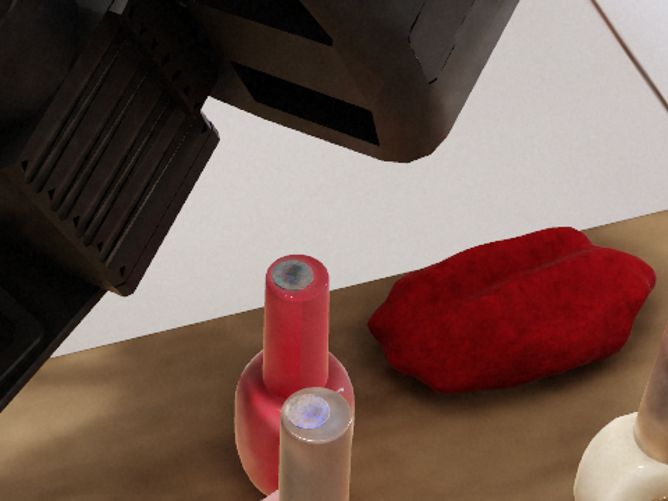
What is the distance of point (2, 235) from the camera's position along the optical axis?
412 mm

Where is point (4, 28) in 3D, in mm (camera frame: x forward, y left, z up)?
(341, 58, 39)

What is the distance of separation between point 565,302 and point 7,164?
184mm

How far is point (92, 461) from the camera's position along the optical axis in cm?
47.8

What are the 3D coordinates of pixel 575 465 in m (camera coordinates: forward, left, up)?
(0.482, -0.060, -0.054)

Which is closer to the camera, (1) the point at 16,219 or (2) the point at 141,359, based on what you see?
(1) the point at 16,219

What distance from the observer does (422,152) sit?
39.8 cm

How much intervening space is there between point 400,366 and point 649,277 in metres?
0.073

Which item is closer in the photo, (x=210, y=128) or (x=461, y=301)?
(x=210, y=128)

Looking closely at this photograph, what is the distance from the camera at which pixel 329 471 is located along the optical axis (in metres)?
0.390

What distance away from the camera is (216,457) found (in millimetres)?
480

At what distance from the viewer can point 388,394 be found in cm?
49.6

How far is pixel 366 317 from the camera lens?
0.514 m

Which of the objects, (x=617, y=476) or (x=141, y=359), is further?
(x=141, y=359)

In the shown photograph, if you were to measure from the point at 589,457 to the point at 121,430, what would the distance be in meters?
0.118

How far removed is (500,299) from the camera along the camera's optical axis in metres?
0.487

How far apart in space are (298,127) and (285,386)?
0.068 metres

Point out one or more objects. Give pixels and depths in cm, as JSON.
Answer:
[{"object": "red cloth", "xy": [518, 324], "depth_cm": 48.8}]
